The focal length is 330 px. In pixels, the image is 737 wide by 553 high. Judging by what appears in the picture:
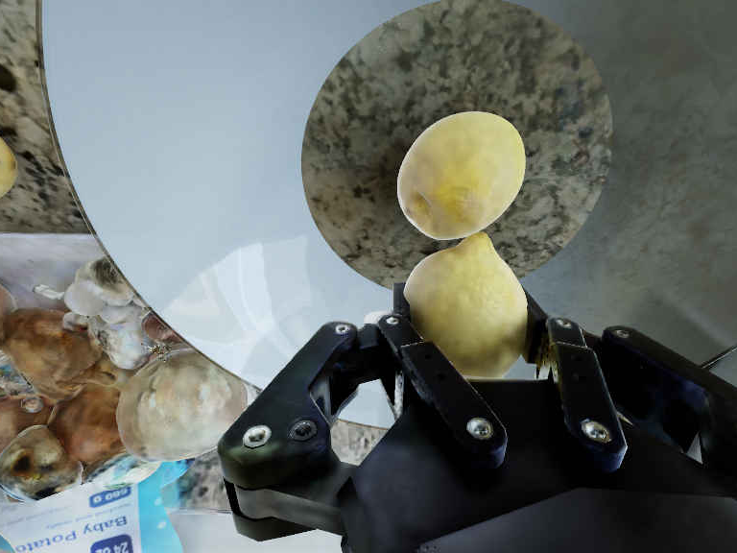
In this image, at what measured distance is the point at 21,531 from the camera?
0.29 metres

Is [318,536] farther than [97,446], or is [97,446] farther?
[318,536]

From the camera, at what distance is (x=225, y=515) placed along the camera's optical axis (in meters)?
0.37

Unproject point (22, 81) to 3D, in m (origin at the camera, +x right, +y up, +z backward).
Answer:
(-0.185, 0.108, -0.204)

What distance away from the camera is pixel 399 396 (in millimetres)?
103

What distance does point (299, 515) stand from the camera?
0.07 meters

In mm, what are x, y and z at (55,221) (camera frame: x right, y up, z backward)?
(-220, 40, -266)

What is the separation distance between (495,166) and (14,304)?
0.36m

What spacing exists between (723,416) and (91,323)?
366mm

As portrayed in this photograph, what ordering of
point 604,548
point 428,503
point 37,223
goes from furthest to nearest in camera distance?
point 37,223
point 428,503
point 604,548

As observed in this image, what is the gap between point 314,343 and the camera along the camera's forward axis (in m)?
0.11

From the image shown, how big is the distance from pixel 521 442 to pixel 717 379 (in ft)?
0.22

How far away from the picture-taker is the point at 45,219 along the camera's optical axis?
26.6cm

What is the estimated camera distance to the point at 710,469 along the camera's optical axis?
64mm

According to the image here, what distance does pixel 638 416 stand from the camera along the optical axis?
0.334 ft

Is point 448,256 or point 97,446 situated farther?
point 97,446

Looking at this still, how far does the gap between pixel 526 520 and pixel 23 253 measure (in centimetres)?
35.9
